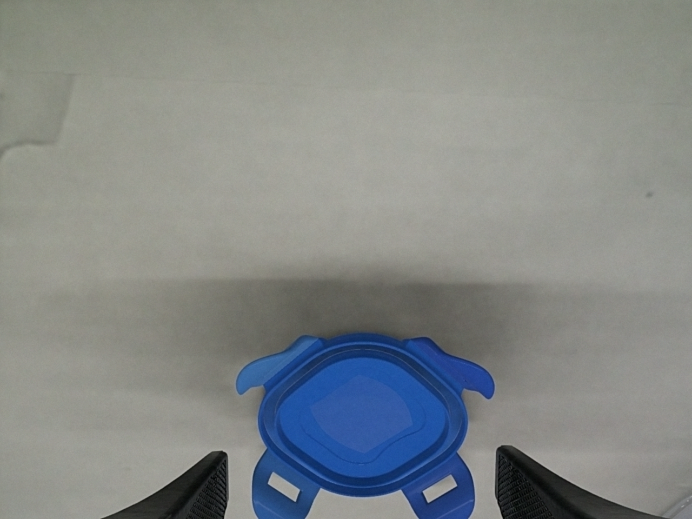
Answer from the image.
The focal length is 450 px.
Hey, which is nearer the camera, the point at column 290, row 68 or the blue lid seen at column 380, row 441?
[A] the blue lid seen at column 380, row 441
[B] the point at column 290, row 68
B

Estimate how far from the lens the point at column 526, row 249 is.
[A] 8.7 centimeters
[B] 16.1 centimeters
B

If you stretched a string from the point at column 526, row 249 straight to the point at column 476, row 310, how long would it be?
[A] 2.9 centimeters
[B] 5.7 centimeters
A

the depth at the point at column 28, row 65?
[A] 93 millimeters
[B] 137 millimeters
B

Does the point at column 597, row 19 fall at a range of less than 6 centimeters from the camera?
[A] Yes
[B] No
B

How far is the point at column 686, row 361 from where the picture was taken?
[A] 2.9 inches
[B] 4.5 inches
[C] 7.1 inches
C

